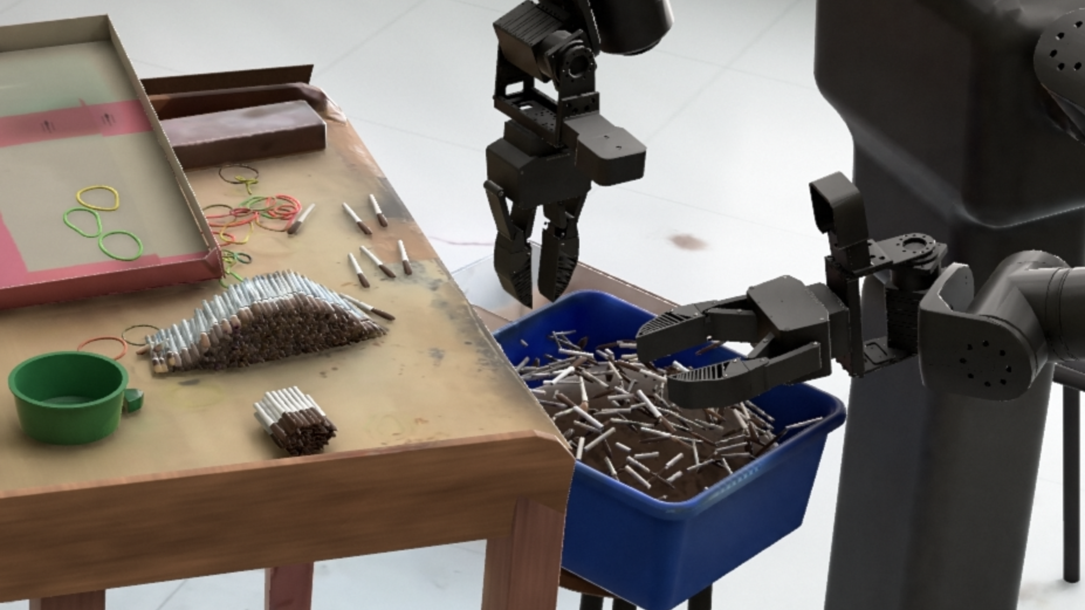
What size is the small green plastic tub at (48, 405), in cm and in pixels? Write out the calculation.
True size ≈ 9.6 cm
Edge pixels: (16, 412), (128, 380)
Size in pixels = √((128 - 16)² + (412 - 380)²) = 116 px
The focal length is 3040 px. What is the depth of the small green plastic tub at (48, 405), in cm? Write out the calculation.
Depth = focal length × true size / size in pixels = 3040 × 9.6 / 116 = 251.6 cm
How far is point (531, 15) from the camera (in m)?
2.623
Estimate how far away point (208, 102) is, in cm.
310.0
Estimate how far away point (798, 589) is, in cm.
397.4
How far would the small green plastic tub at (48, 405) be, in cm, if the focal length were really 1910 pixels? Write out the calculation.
Depth = focal length × true size / size in pixels = 1910 × 9.6 / 116 = 158.1 cm
